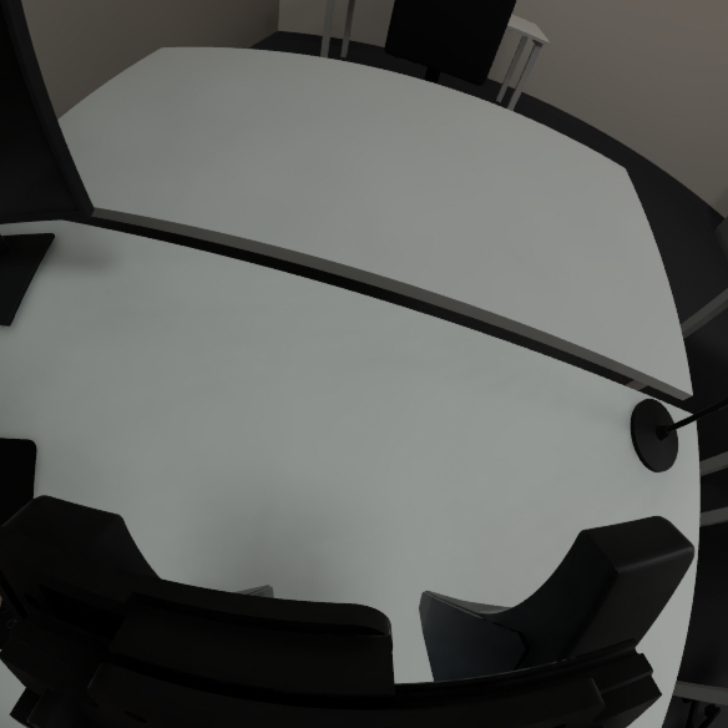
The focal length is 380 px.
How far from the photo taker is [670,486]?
0.409 m

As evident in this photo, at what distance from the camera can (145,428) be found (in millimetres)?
341

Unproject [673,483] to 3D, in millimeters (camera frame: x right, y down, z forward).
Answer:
(454, 174, 412)

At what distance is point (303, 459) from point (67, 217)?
36.0 cm

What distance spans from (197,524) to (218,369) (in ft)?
0.524

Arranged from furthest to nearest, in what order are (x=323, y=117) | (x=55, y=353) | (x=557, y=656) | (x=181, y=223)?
(x=323, y=117)
(x=181, y=223)
(x=55, y=353)
(x=557, y=656)

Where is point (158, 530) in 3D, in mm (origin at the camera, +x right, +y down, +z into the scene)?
(-193, 158, 302)

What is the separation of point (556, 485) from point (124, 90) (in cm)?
114.1

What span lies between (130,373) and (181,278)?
0.435ft

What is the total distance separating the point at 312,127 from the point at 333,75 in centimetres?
28.0

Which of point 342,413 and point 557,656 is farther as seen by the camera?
point 342,413

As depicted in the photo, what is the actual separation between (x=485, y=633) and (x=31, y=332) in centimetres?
54.1

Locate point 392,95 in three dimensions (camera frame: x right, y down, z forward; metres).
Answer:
(0.067, -0.597, 0.704)

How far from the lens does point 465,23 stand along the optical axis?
98.0 centimetres

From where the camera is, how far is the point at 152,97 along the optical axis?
60.3 cm

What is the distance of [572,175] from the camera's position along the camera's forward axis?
69.3 cm

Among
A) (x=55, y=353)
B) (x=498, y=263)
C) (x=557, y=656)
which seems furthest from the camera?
(x=498, y=263)

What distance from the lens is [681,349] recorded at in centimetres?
52.8

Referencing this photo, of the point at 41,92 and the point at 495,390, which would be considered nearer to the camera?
the point at 41,92

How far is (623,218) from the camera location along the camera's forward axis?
664 millimetres

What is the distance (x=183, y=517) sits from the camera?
313mm

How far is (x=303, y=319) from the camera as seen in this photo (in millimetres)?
423

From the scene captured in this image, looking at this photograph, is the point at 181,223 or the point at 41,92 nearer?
the point at 41,92
